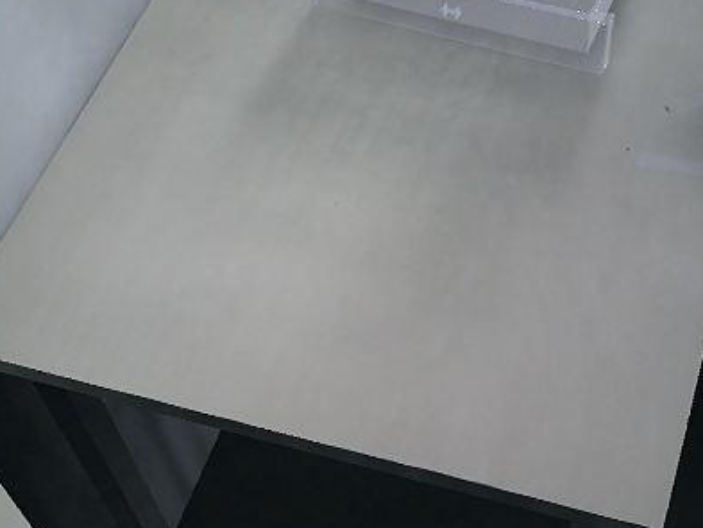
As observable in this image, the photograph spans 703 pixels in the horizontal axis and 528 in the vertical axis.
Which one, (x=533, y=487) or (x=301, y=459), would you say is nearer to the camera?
(x=533, y=487)

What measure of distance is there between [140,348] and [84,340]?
5.6 cm

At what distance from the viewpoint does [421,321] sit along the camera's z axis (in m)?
1.212

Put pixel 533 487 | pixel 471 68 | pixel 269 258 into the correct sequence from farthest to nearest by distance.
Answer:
pixel 471 68
pixel 269 258
pixel 533 487

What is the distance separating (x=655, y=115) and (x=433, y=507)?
802 millimetres

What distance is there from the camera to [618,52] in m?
1.392

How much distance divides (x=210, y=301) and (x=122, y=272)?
99mm

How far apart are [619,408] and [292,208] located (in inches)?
15.36

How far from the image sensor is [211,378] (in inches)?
47.22

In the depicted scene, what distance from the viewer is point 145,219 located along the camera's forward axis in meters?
1.324

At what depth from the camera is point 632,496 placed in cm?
108.3

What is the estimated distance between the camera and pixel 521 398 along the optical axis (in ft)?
3.777

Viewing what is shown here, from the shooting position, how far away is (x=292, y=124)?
1381 millimetres

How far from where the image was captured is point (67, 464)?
1568mm

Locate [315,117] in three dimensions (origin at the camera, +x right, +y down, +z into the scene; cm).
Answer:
(-3.8, -15.6, 138.4)

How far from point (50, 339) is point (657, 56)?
0.694m

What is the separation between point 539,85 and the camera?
137.6 centimetres

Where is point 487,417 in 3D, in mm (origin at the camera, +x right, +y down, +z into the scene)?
(120, 136, 1143)

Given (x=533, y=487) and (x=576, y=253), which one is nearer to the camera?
(x=533, y=487)

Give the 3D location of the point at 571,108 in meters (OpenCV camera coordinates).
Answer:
(0.230, -0.163, 1.352)

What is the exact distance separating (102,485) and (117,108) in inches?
17.67

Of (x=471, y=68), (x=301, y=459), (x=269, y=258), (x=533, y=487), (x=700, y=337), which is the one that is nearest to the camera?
(x=533, y=487)

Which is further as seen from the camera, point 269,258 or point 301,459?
point 301,459
